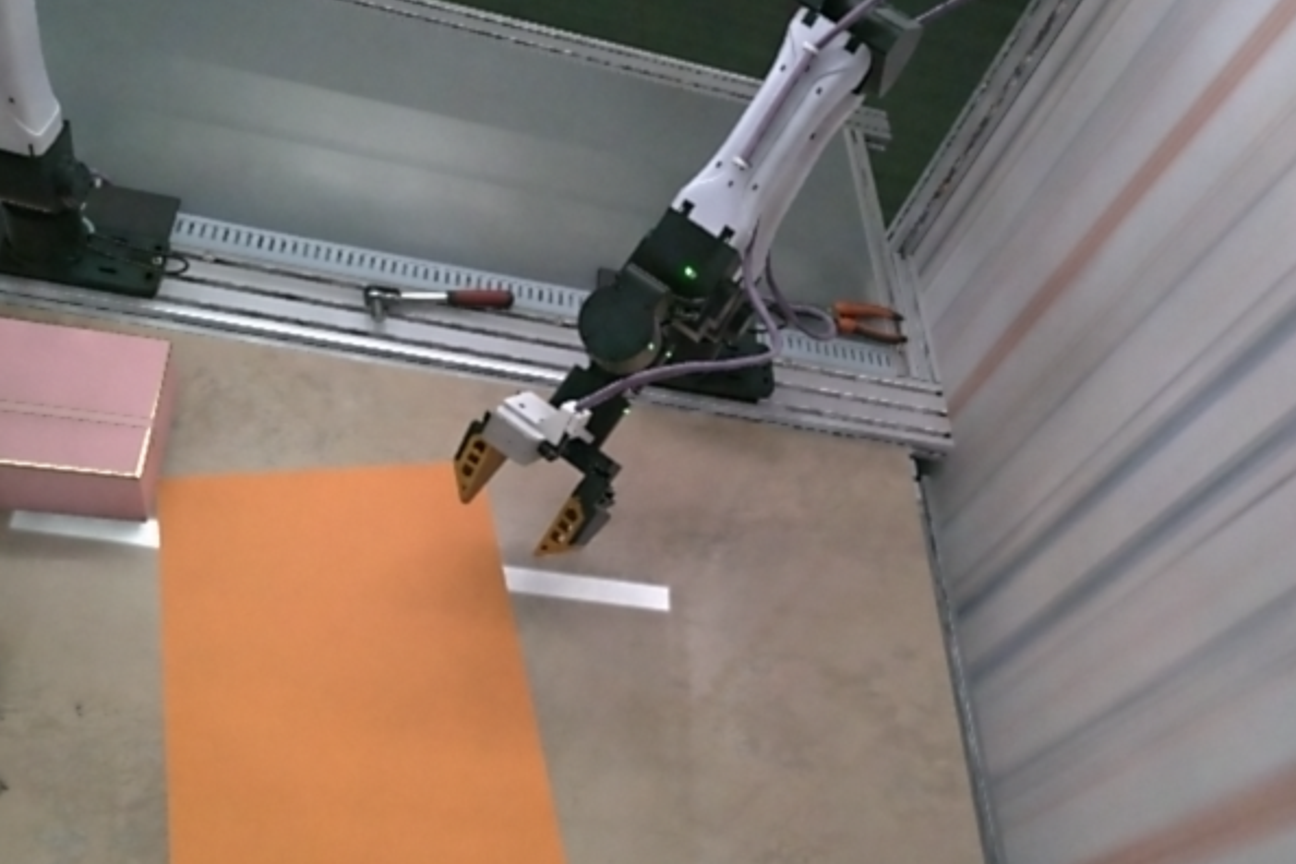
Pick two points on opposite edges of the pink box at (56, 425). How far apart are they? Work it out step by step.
True span ≈ 15.6 cm
Opposite edges: (44, 512), (70, 325)
Span in pixels = √((70 - 44)² + (512 - 325)²) = 189 px
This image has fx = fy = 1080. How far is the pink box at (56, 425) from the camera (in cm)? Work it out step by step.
Depth = focal length · true span / span in pixels = 1080 · 15.6 / 189 = 89.1 cm
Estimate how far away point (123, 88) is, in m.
1.152
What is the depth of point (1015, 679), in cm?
103.1
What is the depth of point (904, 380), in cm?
123.9
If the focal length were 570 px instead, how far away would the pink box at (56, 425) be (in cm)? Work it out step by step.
Depth = focal length · true span / span in pixels = 570 · 15.6 / 189 = 47.0 cm
